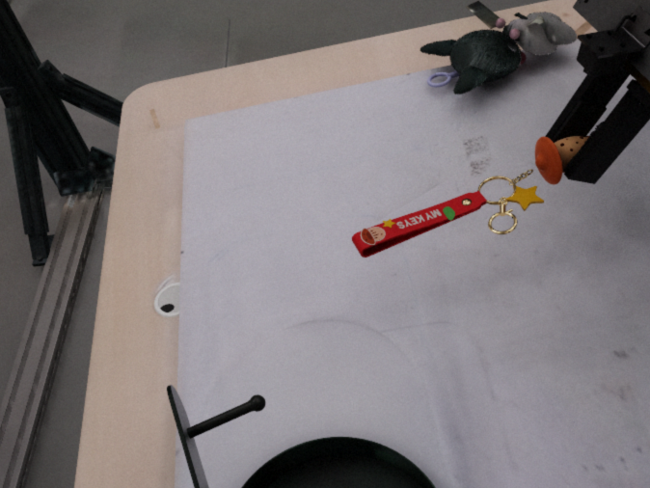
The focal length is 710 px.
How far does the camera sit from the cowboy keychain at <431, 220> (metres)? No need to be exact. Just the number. 0.55
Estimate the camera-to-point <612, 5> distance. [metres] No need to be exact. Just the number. 0.51
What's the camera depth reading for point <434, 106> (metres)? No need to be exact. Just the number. 0.74
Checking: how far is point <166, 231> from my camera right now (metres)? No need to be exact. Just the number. 0.72
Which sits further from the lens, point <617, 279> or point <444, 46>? point <444, 46>
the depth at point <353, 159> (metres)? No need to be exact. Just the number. 0.71
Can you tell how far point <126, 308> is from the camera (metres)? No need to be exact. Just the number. 0.66
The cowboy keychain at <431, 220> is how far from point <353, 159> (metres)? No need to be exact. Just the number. 0.19
